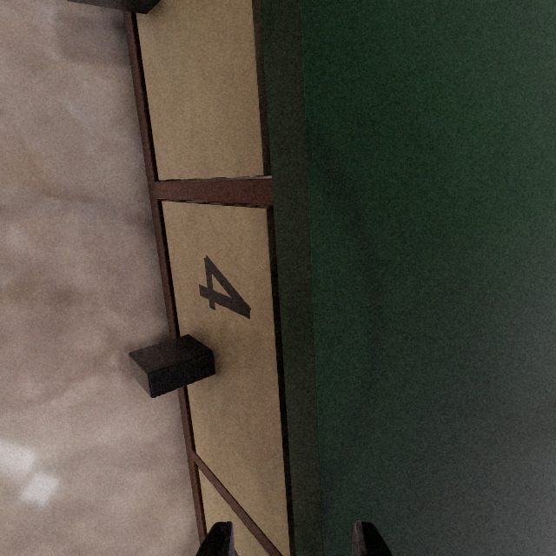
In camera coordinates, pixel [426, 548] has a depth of 13.5cm.
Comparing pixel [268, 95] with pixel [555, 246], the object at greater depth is pixel [555, 246].
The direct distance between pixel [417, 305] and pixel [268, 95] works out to 6.4cm.
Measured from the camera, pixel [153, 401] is 16.6cm away.
